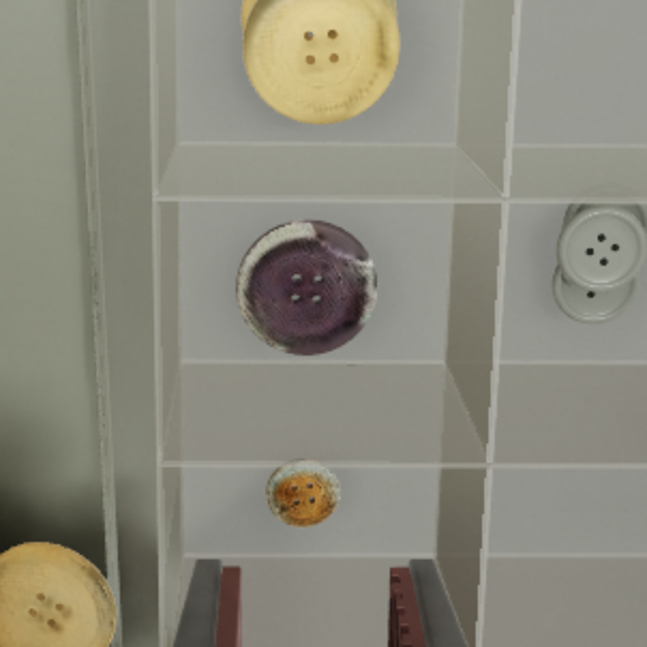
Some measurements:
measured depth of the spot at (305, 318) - 22.0 centimeters
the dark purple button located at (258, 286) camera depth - 21.7 centimeters
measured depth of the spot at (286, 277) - 21.7 centimeters
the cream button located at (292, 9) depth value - 19.5 centimeters
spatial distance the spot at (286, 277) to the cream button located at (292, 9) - 5.4 centimeters
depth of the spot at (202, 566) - 17.1 centimeters
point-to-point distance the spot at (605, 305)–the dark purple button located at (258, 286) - 7.0 centimeters
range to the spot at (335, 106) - 20.1 centimeters
